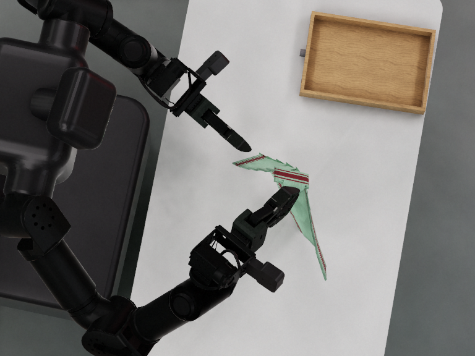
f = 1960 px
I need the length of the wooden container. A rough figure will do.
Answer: approx. 0.3 meters
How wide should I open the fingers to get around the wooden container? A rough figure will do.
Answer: approx. 0.2 meters
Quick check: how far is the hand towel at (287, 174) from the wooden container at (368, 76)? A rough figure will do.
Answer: approx. 0.6 meters
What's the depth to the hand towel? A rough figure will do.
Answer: approx. 4.1 meters
